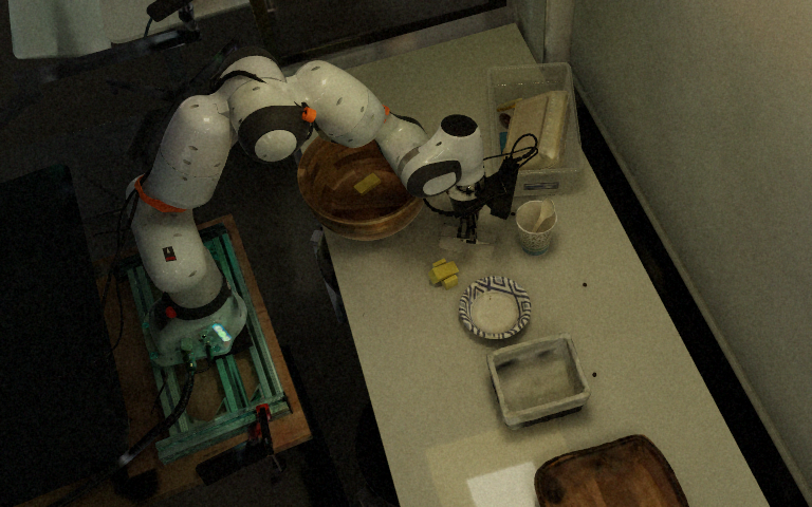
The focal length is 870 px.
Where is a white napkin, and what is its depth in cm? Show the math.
Pixel: (481, 249)
Edge pixels: (437, 235), (494, 247)
Size in the image = sqrt((494 - 437)^2 + (247 - 235)^2) = 58 px
Real size ≈ 13.2 cm
Distance = focal length * real size / size in the image = 870 * 13.2 / 58 = 198.0 cm
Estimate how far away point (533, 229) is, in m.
1.91
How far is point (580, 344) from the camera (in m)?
1.81
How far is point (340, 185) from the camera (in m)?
2.08
